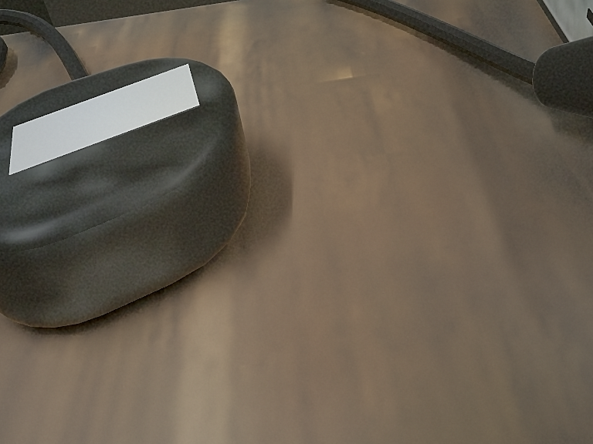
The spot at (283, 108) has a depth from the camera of 0.21 m.
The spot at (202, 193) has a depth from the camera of 0.16 m.
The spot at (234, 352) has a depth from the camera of 0.15 m.
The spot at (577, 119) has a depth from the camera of 0.19 m.
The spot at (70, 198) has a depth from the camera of 0.15 m.
